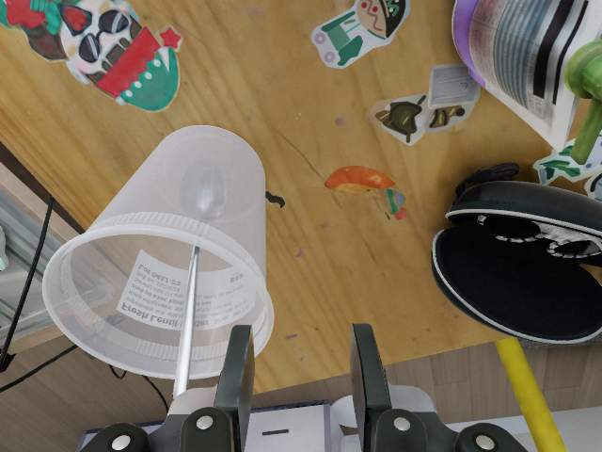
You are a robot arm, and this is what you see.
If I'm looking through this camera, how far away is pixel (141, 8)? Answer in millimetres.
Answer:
Around 257 mm
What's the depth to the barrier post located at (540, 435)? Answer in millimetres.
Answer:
Around 1027 mm
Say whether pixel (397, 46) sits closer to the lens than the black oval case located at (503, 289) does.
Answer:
Yes
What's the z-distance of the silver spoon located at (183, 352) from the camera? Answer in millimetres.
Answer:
Around 257 mm
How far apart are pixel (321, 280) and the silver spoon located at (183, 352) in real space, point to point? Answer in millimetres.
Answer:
Around 169 mm
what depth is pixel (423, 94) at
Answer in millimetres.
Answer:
Around 287 mm
